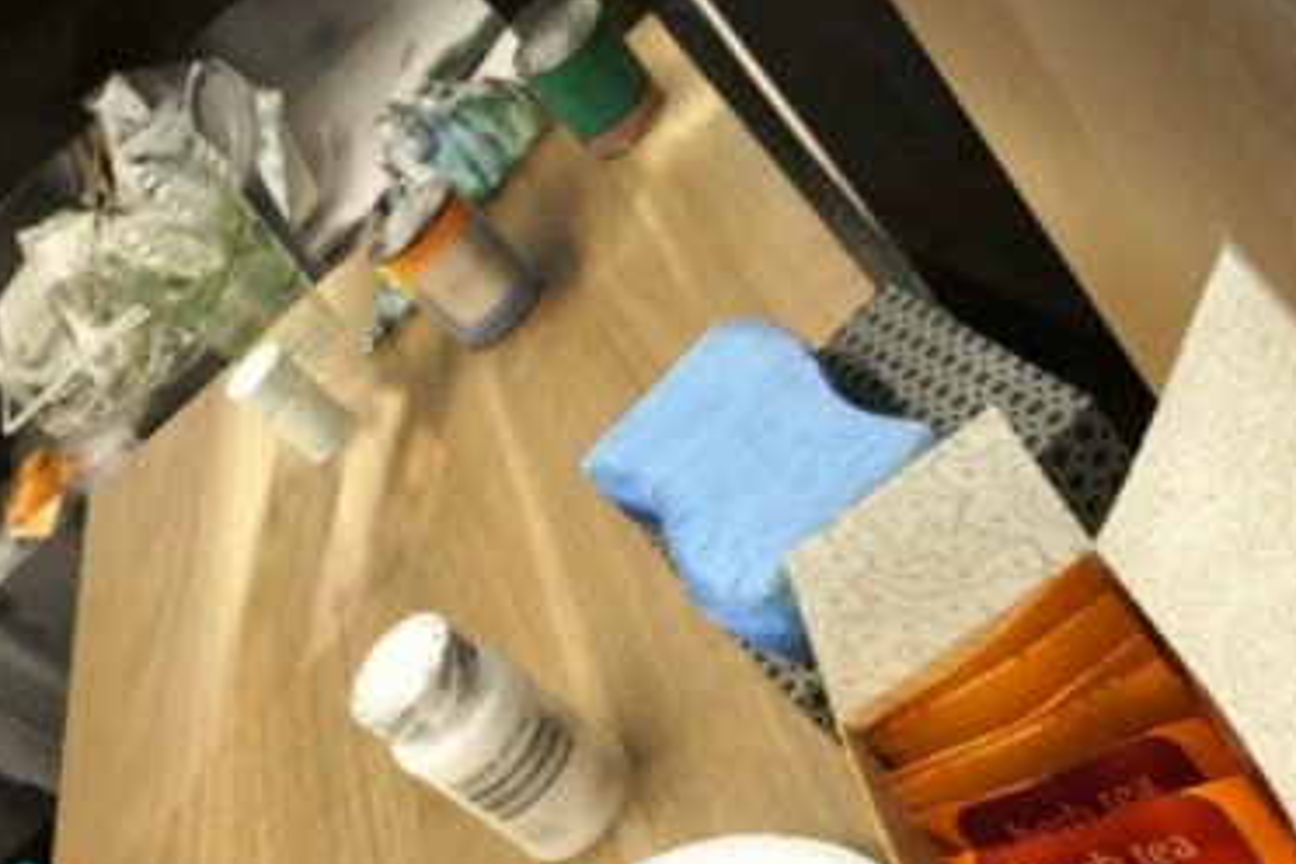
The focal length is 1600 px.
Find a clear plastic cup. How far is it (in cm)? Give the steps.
Location: (228, 256)
Edges: (174, 237), (324, 375)
Span in the image = √((324 - 174)² + (375 - 237)²) = 204 px
True span ≈ 10.7 cm
Distance = focal length × true span / span in the image = 1600 × 10.7 / 204 = 83.9 cm
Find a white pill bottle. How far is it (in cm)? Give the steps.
Location: (510, 750)
Edges: (477, 818), (565, 703)
Span in the image = √((565 - 477)² + (818 - 703)²) = 145 px
True span ≈ 4.5 cm
Distance = focal length × true span / span in the image = 1600 × 4.5 / 145 = 49.7 cm
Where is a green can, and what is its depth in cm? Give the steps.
Location: (618, 81)
Edges: (540, 18), (641, 139)
Span in the image = √((641 - 540)² + (139 - 18)²) = 158 px
True span ≈ 7.9 cm
Distance = focal length × true span / span in the image = 1600 × 7.9 / 158 = 80.0 cm
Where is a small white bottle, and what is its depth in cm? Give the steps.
Location: (273, 371)
Edges: (244, 360), (341, 447)
Span in the image = √((341 - 244)² + (447 - 360)²) = 130 px
True span ≈ 6.2 cm
Distance = focal length × true span / span in the image = 1600 × 6.2 / 130 = 76.3 cm
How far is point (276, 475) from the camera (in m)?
0.834
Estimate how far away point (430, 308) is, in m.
0.754
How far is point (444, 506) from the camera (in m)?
0.704
